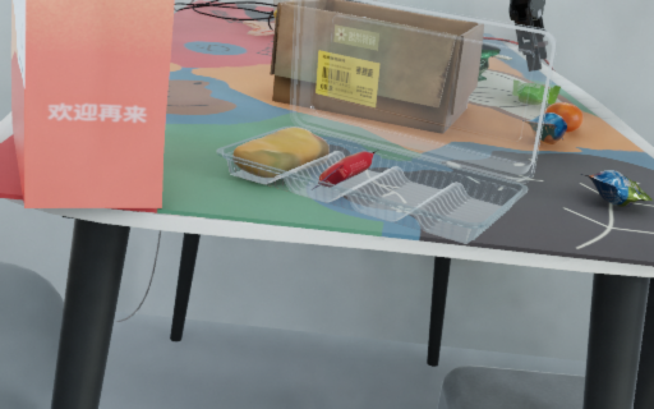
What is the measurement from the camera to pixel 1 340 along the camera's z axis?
87.1 centimetres

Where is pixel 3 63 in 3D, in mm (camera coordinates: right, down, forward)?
(-671, -292, 1730)

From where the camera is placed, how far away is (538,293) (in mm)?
1891

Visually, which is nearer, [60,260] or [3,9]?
[3,9]

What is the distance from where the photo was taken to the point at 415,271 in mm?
1877

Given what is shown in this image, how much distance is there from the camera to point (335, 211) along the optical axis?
0.60 metres

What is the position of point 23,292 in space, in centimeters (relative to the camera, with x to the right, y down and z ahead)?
(-35.7, 10.3, 98.3)

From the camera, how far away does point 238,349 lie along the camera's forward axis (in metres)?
1.82

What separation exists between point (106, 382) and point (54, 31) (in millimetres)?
1253

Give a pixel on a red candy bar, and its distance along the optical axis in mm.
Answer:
(360,162), 645 mm

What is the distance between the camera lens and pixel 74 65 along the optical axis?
51.8 centimetres

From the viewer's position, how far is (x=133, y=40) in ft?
1.72

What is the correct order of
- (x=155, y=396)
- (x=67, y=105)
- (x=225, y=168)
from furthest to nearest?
1. (x=155, y=396)
2. (x=225, y=168)
3. (x=67, y=105)

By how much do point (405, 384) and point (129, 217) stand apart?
1290mm

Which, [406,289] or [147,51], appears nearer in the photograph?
[147,51]

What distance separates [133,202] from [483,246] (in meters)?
0.24

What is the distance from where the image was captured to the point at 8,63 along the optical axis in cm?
173.0

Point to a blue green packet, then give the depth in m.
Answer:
[622,197], 0.666 m

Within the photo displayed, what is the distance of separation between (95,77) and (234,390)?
1228 mm

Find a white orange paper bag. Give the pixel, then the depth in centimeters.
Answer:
(115, 87), 53.0 centimeters
